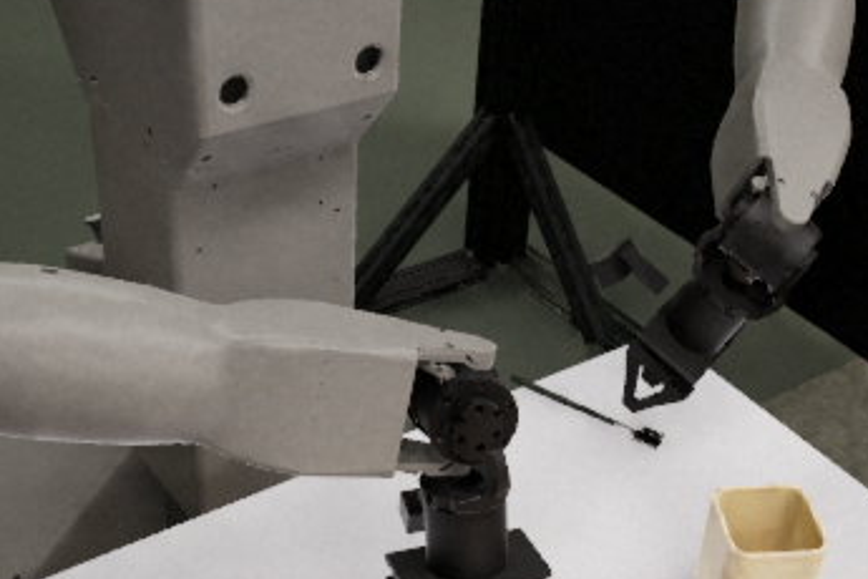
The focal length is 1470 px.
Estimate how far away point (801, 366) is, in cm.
266.0
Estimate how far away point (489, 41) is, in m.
2.52
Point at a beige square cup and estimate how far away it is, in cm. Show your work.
Position in the image: (773, 524)
Opposite edges: (700, 554), (819, 578)
Apparent size = √((819 − 700)² + (578 − 554)²) = 121 px
Physical size ≈ 9.8 cm
Distance = focal length × physical size / apparent size = 1470 × 9.8 / 121 = 119.1 cm
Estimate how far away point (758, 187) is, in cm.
116.9
